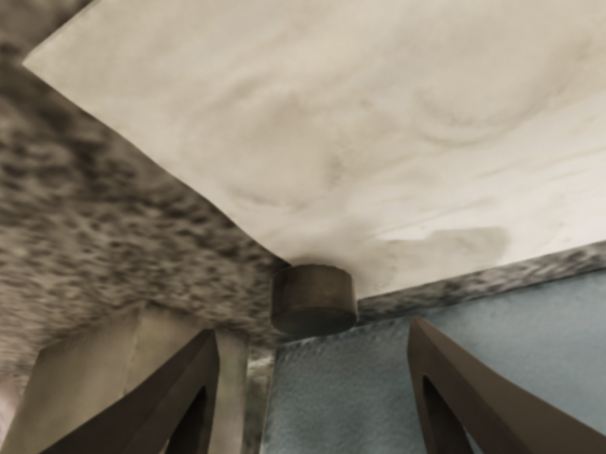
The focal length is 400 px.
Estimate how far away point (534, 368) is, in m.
0.12
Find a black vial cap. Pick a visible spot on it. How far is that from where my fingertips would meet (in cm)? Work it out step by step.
Where the fingertips would meet: pixel (311, 341), depth ≈ 11.1 cm
Black vial cap: pixel (315, 294), depth ≈ 10.5 cm
Ahead = object depth - fingertip depth = 10.5 - 11.1 = -0.6 cm
Right of the fingertips ≈ 0.1 cm
Down from the fingertips ≈ -1.4 cm
Straight-line distance = √(ahead² + right² + down²) = √((-0.6)² + 0.1² + (-1.4)²) = 1.5 cm
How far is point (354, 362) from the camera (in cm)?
14.9
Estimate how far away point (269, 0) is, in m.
0.05
